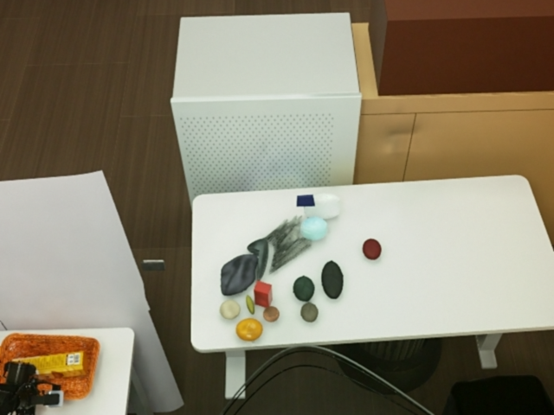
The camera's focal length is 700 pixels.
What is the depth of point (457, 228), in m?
2.394
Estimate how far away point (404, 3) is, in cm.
226.4
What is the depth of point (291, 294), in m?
2.252
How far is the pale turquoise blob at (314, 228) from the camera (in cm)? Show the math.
Real size ≈ 8.8 cm
Edge pixels: (300, 228), (326, 228)
Apparent size = 326 - 300 = 26 px
Depth = focal length × real size / apparent size = 700 × 8.8 / 26 = 236.9 cm
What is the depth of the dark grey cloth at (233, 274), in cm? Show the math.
Real size ≈ 11.1 cm
Edge pixels: (220, 274), (255, 274)
Apparent size = 255 - 220 = 35 px
Depth = focal length × real size / apparent size = 700 × 11.1 / 35 = 222.0 cm
